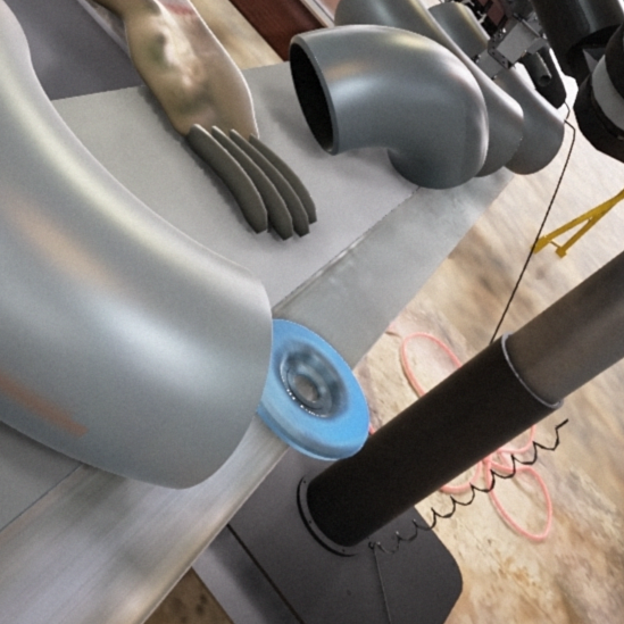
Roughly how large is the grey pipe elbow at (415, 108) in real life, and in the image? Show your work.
Actual size ≈ 21.7 cm
Opposite edges: (290, 65), (488, 134)
Apparent size = √((488 - 290)² + (134 - 65)²) = 210 px
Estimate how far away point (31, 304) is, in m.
0.303
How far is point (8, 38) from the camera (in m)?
0.358
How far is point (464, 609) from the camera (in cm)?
256.8
